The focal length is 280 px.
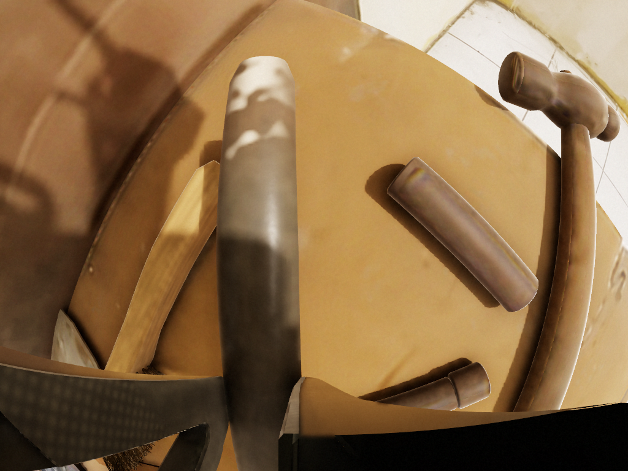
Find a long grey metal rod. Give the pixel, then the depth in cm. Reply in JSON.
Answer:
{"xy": [260, 199], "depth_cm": 5.6}

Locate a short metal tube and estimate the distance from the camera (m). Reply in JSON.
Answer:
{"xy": [462, 229], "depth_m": 0.091}

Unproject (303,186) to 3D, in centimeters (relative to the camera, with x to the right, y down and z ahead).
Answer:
(-0.4, -2.1, 12.0)

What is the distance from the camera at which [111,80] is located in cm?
9.3

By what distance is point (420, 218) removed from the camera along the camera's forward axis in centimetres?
10.0

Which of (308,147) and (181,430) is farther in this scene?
(308,147)

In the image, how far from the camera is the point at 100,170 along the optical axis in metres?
0.118

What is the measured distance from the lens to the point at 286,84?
60mm

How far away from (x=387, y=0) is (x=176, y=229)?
0.400 meters

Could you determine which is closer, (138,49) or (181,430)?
(181,430)

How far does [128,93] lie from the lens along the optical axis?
0.106 metres

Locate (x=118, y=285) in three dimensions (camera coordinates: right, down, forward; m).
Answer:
(-0.115, 0.029, 0.133)

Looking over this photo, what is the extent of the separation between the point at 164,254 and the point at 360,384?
101 millimetres

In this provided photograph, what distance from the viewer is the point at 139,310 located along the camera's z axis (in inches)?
4.07

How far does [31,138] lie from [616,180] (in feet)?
3.519

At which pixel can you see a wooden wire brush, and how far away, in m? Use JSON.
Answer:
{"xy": [187, 233], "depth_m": 0.101}

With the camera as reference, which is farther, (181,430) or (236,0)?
(236,0)

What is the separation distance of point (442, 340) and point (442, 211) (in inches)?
2.22

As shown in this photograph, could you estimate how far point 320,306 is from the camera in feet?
0.377

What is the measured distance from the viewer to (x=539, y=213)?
0.102 metres

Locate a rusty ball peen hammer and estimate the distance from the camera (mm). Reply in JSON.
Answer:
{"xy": [573, 114], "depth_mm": 84}
